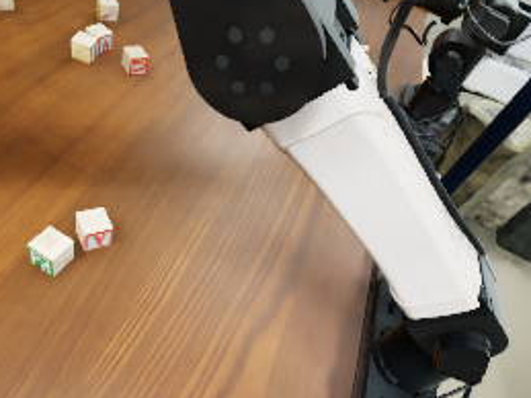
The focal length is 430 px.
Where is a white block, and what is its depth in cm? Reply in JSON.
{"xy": [48, 259], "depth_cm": 40.1}
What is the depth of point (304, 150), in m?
0.235
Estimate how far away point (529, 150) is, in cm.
153.7
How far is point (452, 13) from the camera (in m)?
0.616
